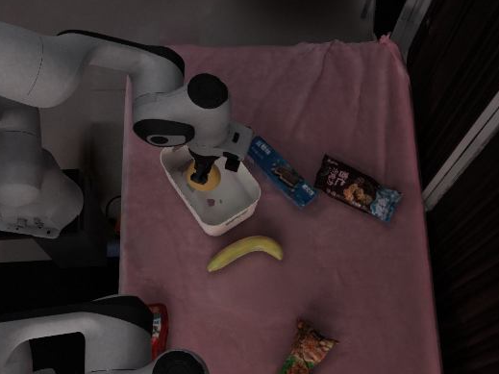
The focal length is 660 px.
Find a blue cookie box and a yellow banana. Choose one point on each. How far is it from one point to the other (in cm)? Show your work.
Blue cookie box: at (292, 179), depth: about 160.3 cm
Yellow banana: at (260, 244), depth: about 156.4 cm
Offset in the image plane: about 17.8 cm
Depth offset = 160.3 - 156.4 = 3.9 cm
Distance = sqrt(offset in the image plane^2 + depth offset^2) = sqrt(17.8^2 + 3.9^2) = 18.2 cm
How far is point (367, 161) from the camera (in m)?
1.662
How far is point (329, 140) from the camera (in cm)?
168.3
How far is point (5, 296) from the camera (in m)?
2.147
